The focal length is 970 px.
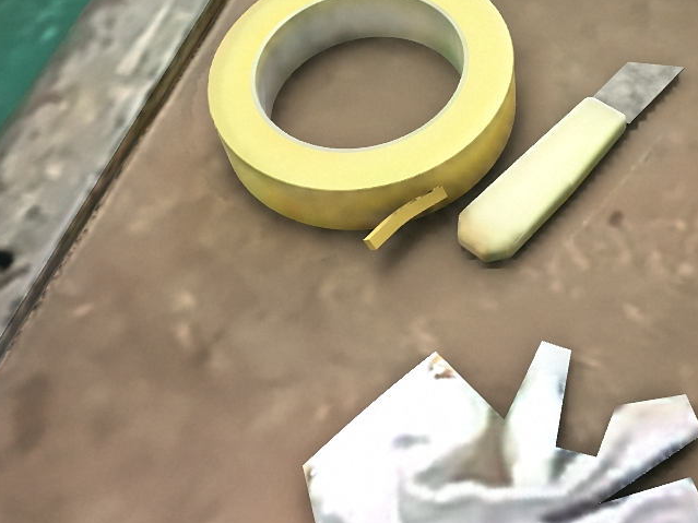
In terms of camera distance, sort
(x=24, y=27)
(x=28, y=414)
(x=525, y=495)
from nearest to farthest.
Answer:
(x=525, y=495) → (x=28, y=414) → (x=24, y=27)

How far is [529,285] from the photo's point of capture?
12.56 inches

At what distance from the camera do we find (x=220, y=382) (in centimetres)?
31.9

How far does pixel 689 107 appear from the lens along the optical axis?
34.7cm

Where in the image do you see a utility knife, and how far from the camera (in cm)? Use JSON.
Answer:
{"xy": [544, 187], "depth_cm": 32.8}

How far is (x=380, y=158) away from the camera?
1.073 ft

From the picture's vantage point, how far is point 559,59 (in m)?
0.369

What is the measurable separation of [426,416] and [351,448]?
0.024 meters

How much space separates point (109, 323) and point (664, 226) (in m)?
0.192

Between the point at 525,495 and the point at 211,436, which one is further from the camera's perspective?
the point at 211,436

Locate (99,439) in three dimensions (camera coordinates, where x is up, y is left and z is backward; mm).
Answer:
(-57, 79, -316)

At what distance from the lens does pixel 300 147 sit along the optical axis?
33.5 cm

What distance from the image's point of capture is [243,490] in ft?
0.979

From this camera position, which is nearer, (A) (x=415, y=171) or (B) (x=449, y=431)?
(B) (x=449, y=431)

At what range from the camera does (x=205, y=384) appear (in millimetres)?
320

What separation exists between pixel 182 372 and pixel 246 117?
92 mm

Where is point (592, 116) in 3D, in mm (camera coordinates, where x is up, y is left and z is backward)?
(52, -86, -340)

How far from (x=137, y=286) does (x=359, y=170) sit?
0.292ft

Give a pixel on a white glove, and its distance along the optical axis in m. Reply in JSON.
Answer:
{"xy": [491, 503], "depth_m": 0.268}
